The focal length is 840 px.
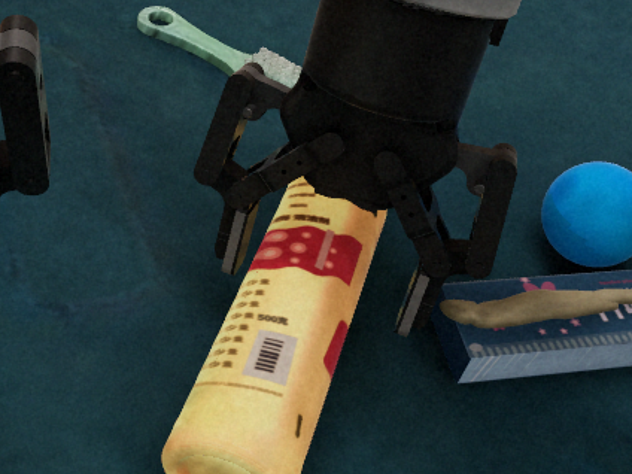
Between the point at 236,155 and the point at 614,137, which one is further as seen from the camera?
the point at 614,137

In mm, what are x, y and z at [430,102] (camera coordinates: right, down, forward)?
(47, -55, 346)

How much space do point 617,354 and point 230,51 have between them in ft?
1.061

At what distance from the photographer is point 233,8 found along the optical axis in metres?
0.645

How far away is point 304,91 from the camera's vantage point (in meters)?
0.375

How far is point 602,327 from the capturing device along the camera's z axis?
459 mm

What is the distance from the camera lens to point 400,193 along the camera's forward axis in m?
0.380

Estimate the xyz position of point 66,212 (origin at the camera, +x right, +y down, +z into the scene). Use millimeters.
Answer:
(-143, -14, 476)

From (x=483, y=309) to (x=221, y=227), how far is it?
14.1cm

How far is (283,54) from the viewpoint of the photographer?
617 mm

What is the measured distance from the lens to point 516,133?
1.977 feet

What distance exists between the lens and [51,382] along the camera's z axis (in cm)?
40.2

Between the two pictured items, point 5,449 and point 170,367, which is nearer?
point 5,449

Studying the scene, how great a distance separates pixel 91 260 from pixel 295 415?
0.538 ft

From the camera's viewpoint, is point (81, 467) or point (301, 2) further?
point (301, 2)

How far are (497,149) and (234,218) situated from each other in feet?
0.421

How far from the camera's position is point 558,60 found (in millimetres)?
677
